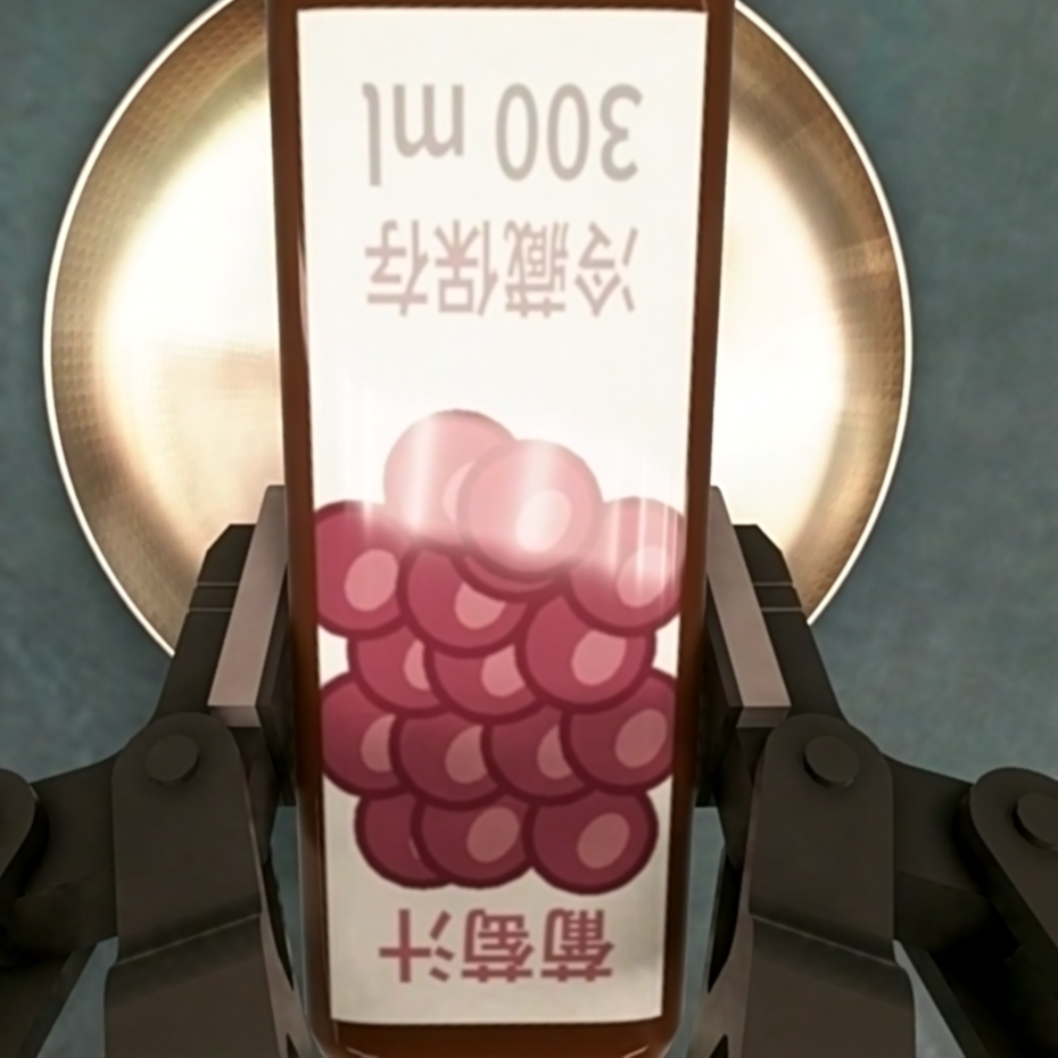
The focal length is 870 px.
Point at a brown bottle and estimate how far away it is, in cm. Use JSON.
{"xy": [553, 854], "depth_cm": 10.1}
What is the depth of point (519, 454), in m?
0.09
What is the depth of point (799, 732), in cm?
8.8
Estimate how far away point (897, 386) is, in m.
0.14
